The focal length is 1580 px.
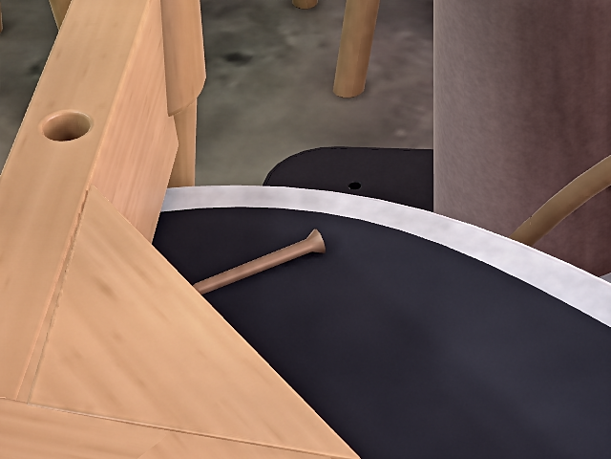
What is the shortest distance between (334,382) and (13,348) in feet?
0.34

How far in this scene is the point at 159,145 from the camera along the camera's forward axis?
1.593 ft

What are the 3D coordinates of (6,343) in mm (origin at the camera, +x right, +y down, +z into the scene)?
(-68, 26, 359)

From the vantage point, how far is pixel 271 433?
1.089ft

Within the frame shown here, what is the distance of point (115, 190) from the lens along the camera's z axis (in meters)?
0.43

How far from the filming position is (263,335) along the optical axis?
0.45 meters

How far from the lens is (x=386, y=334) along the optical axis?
44.3 centimetres

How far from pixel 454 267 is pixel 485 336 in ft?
0.10

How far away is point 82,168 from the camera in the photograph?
40.8 centimetres

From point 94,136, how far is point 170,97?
0.08 meters

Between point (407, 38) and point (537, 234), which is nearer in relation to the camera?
point (537, 234)

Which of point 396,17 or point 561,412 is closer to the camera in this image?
point 561,412

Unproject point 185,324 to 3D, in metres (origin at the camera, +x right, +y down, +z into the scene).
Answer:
(-0.027, 0.022, 0.360)

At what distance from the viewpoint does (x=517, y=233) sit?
25.95 inches

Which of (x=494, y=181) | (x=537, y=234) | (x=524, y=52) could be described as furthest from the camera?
(x=494, y=181)

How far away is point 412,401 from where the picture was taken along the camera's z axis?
42.2 cm

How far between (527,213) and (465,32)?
13.5 cm
